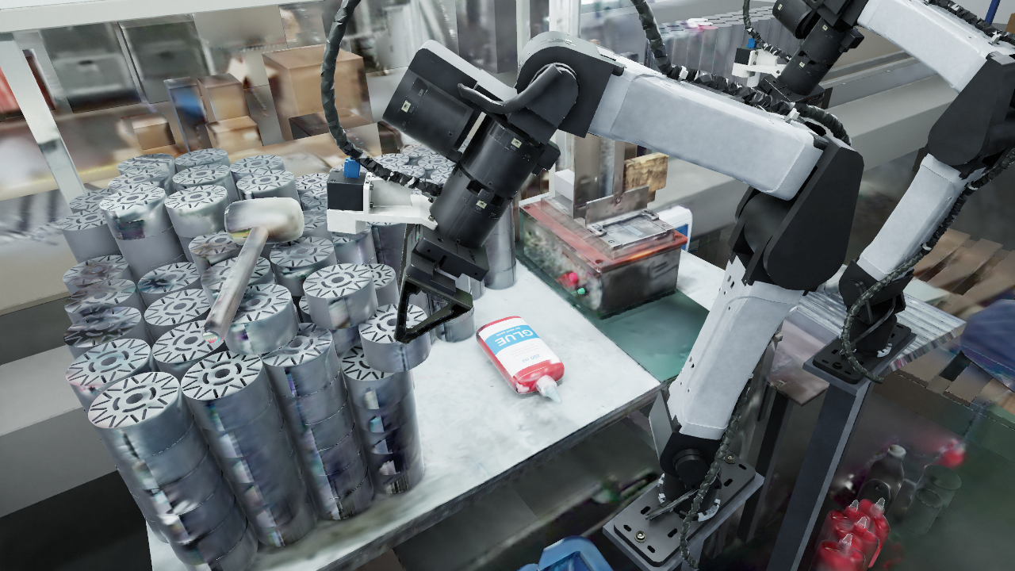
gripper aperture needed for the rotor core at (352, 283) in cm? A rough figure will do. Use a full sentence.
The rotor core at (352, 283) is roughly 7 cm across.
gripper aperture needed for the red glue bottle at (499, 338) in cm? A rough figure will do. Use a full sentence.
The red glue bottle at (499, 338) is roughly 9 cm across.
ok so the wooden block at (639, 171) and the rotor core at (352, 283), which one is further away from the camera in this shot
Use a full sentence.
Out of the wooden block at (639, 171) and the rotor core at (352, 283), the one further from the camera is the wooden block.
